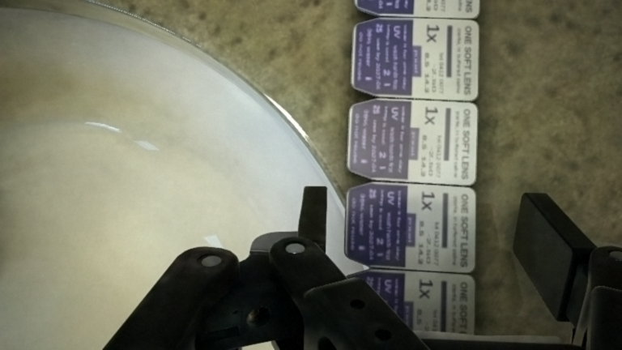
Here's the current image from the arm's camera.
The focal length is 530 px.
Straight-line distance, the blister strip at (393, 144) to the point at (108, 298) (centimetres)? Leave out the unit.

22.8

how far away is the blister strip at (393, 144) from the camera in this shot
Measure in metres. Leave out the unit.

0.182

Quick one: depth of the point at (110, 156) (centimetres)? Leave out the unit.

33.4

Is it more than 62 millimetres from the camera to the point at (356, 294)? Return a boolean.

True

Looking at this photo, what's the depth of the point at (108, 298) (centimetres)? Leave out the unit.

32.6

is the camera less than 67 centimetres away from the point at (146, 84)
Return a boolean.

True

